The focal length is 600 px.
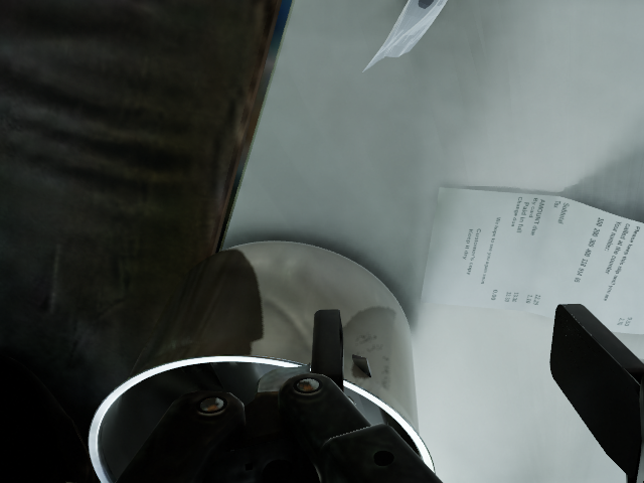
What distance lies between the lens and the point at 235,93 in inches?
20.44

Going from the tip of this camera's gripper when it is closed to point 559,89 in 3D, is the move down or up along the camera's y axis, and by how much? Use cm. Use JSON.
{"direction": "up", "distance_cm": 9.6}

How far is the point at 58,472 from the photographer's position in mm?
662

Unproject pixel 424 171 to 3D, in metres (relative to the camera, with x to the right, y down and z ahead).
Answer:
(0.053, -0.036, 0.309)

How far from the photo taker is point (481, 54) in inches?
10.74

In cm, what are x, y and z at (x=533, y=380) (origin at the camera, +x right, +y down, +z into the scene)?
(13.7, 9.0, 38.8)

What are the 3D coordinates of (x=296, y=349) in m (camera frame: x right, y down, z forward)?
(-0.011, 0.048, 0.264)

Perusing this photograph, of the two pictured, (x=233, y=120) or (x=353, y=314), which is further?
(x=233, y=120)

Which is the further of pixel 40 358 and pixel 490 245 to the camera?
pixel 40 358

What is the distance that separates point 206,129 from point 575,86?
1.136 feet

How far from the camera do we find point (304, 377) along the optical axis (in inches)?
4.74

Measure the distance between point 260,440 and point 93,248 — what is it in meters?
0.571

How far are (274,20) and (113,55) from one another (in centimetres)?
14.0

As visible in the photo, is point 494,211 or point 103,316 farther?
point 103,316

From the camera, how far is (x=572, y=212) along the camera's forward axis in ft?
1.016

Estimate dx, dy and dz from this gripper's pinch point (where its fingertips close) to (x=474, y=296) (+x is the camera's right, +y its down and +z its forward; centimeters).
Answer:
(5.5, 0.7, 18.4)

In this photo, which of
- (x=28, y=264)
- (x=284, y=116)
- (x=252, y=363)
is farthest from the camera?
(x=28, y=264)

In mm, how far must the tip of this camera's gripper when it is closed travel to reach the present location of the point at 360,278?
160

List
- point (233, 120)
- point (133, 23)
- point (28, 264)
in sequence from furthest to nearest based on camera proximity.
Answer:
point (28, 264) → point (233, 120) → point (133, 23)

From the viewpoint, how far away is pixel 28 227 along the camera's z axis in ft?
2.054

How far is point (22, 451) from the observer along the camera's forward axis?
65.8 cm

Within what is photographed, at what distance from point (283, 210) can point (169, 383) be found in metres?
0.141

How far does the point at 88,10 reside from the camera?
49.0 cm

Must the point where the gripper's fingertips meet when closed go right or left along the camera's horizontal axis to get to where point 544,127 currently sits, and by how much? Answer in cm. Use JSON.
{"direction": "right", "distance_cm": 7.4}

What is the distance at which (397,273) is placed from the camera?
1.144 ft

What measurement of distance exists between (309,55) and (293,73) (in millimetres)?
12

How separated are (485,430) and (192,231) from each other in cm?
34.1
